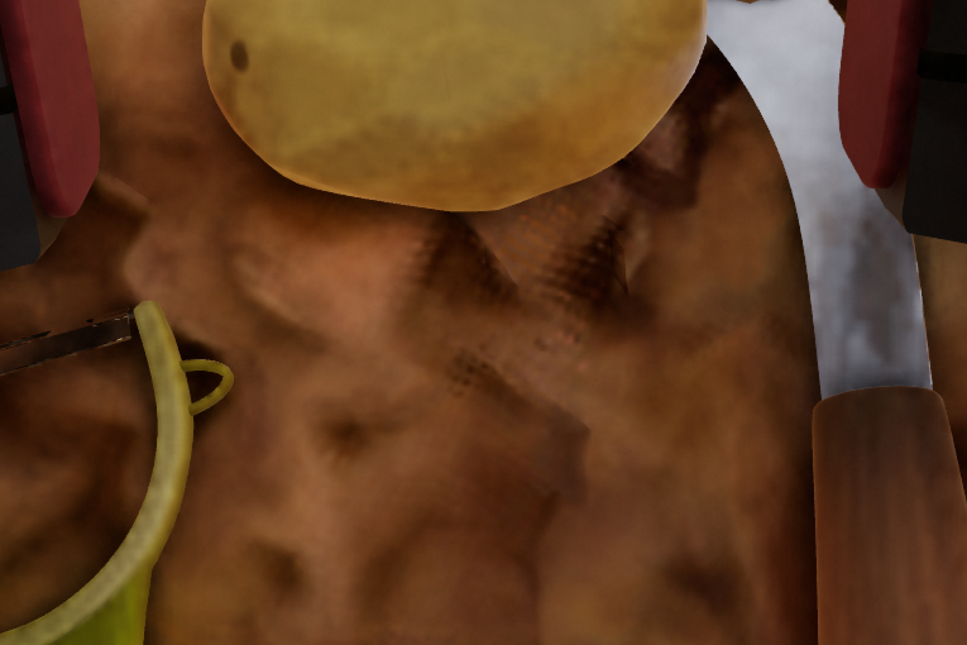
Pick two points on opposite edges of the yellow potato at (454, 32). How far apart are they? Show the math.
Actual span ≈ 6.5 cm
Edge pixels: (202, 32), (706, 32)
Apparent span = 706 - 202 = 504 px
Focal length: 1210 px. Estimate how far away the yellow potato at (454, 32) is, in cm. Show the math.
Depth = focal length * actual span / apparent span = 1210 * 6.5 / 504 = 15.6 cm
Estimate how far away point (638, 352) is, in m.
0.18
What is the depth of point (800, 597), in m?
0.18
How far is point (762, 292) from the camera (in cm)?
19.0
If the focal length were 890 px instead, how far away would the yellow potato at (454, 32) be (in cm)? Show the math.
Depth = focal length * actual span / apparent span = 890 * 6.5 / 504 = 11.5 cm
